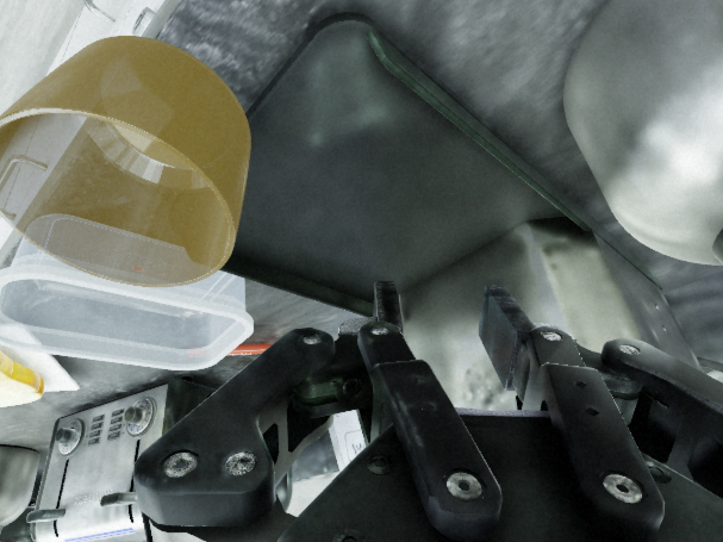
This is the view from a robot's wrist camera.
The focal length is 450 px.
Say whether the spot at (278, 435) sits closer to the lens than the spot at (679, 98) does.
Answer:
Yep
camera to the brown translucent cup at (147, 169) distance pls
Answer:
Relative to the camera, the brown translucent cup at (147, 169) sits at a depth of 28.3 cm.
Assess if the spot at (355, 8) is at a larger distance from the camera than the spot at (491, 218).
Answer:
Nope
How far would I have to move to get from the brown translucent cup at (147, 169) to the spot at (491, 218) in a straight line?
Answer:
The distance from the brown translucent cup at (147, 169) to the spot at (491, 218) is 25.7 cm.
